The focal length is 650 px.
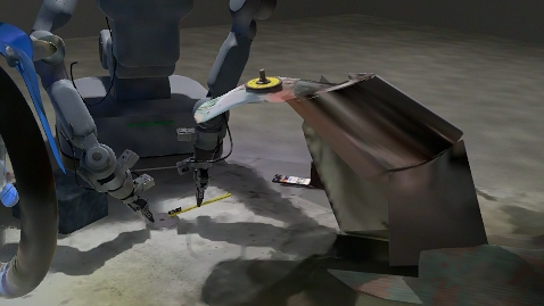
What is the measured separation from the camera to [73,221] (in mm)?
1907

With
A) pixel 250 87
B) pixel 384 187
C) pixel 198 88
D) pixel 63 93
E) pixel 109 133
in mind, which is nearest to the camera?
pixel 250 87

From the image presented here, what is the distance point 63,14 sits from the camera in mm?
1880

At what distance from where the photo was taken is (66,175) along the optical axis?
6.715 ft

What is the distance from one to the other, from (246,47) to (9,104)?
80.5cm

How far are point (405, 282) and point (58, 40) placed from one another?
40.75 inches

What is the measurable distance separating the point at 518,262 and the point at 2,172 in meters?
1.294

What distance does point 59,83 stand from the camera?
1.780 metres

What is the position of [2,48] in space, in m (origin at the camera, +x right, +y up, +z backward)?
(-0.549, 0.214, -1.332)

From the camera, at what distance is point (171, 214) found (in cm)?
201.4

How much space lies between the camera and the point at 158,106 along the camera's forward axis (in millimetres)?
2256

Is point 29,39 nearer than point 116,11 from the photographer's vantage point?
Yes

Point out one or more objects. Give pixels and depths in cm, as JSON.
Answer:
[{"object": "blue motorcycle", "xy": [38, 223], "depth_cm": 124.7}]

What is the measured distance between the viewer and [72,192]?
1.921 metres

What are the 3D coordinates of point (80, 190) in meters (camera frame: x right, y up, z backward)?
(-0.572, -0.112, -1.939)

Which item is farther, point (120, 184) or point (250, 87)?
point (120, 184)

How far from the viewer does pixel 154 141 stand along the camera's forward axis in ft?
7.355

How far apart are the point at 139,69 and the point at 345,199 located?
82.1 centimetres
